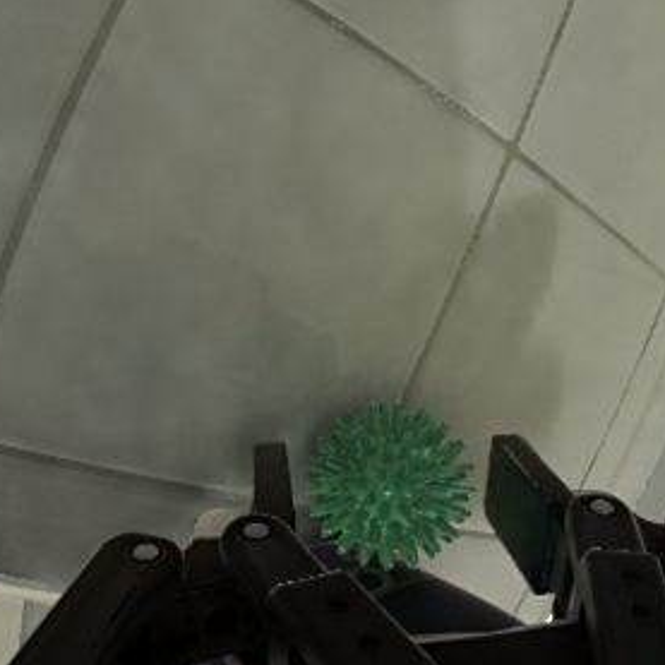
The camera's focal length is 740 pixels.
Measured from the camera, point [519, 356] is 22.2 centimetres away.
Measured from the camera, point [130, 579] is 10.4 centimetres away.
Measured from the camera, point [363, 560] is 16.6 centimetres away.
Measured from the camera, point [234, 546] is 11.4 centimetres away.
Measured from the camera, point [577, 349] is 23.9 centimetres away.
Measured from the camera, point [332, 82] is 15.7 centimetres away.
